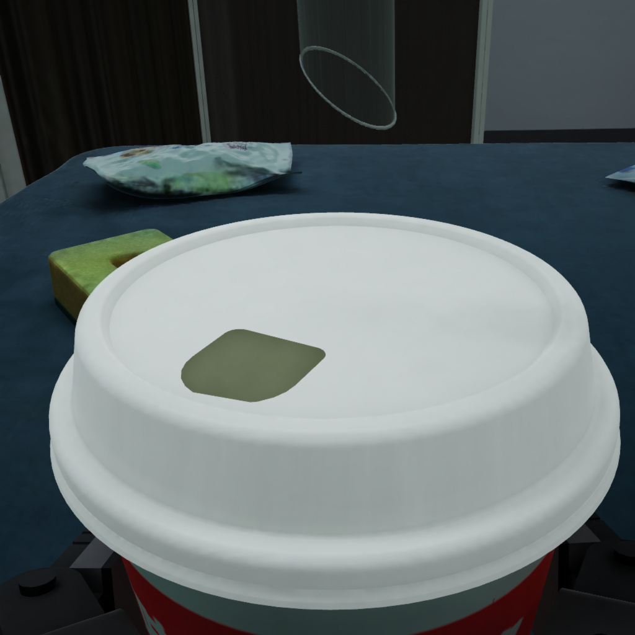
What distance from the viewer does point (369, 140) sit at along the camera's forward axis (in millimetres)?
1418

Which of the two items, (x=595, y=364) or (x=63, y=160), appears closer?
(x=595, y=364)

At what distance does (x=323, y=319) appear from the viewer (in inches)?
3.73

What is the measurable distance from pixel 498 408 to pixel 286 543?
2.5cm

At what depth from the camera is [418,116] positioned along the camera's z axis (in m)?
1.400

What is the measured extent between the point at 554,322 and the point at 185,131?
130.7 cm

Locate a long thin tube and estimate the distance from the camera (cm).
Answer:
(341, 33), 7.9 cm

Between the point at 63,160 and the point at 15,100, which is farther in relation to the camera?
the point at 63,160

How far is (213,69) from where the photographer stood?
53.06 inches

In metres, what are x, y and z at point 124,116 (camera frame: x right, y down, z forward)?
(-0.296, -0.309, 1.108)

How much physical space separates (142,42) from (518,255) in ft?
3.804

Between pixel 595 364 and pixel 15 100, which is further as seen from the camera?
pixel 15 100

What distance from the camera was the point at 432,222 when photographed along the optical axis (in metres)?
0.123

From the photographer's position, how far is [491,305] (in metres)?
0.097

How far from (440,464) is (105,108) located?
1.075m

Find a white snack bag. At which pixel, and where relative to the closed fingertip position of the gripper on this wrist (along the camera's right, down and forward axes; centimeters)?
(200,167), offset (-10.2, -16.8, 46.0)

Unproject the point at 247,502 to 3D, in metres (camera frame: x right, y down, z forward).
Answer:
(-0.007, 0.019, 0.073)

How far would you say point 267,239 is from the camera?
0.122m

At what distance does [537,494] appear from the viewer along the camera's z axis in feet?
0.254
